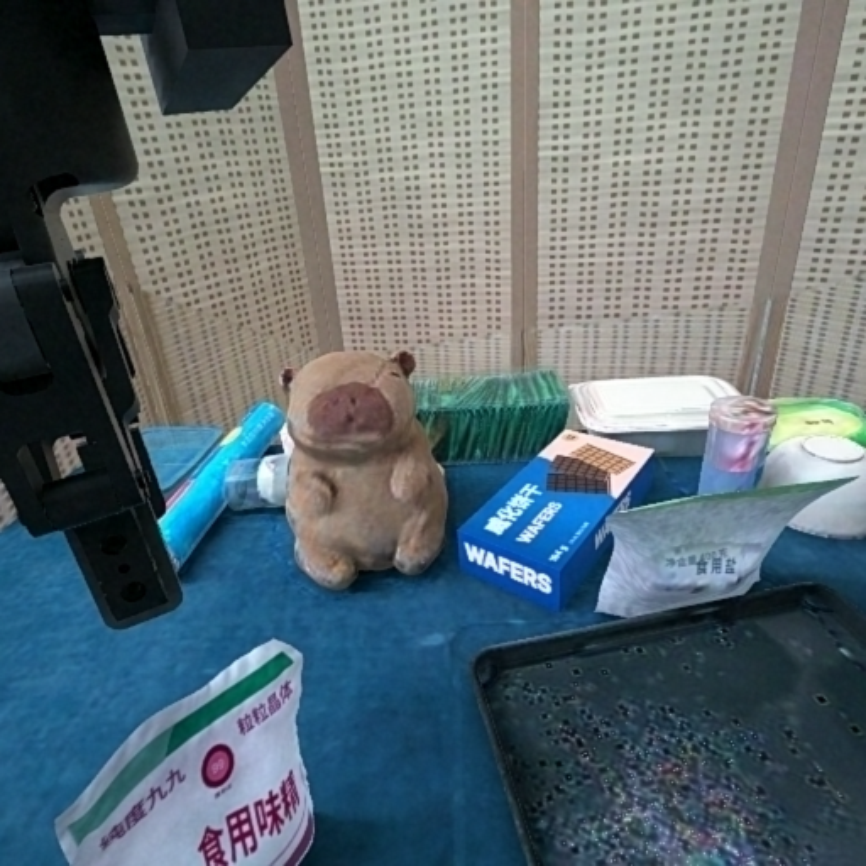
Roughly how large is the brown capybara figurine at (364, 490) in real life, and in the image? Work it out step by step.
Real span ≈ 19.0 cm
Edge pixels: (336, 351), (380, 569)
Span in pixels = sqrt((380 - 336)^2 + (569 - 351)^2) = 222 px
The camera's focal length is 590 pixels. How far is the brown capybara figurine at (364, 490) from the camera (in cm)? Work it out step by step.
Depth = focal length * real span / span in pixels = 590 * 19.0 / 222 = 50.5 cm
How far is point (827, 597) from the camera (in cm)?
44.6
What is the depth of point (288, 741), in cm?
29.4
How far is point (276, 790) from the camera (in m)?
0.281
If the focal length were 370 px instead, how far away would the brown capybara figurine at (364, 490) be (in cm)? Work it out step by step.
Depth = focal length * real span / span in pixels = 370 * 19.0 / 222 = 31.7 cm
